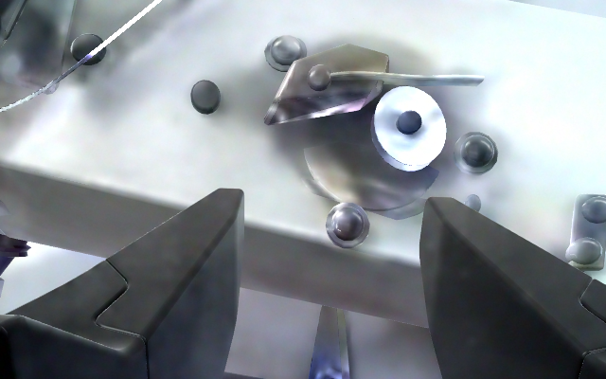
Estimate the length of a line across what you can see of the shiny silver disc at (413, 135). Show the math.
True size ≈ 2.0 cm
Edges: (379, 101), (435, 157)
Apparent size = sqrt((435 - 379)^2 + (157 - 101)^2) = 79 px
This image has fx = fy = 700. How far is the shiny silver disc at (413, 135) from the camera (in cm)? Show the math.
Distance from the camera = focal length * true size / apparent size = 700 * 2.0 / 79 = 17.7 cm
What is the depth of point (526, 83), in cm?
19.4
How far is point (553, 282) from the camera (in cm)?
7.6
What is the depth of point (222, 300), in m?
0.092
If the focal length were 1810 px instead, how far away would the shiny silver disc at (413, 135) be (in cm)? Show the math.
Distance from the camera = focal length * true size / apparent size = 1810 * 2.0 / 79 = 45.8 cm
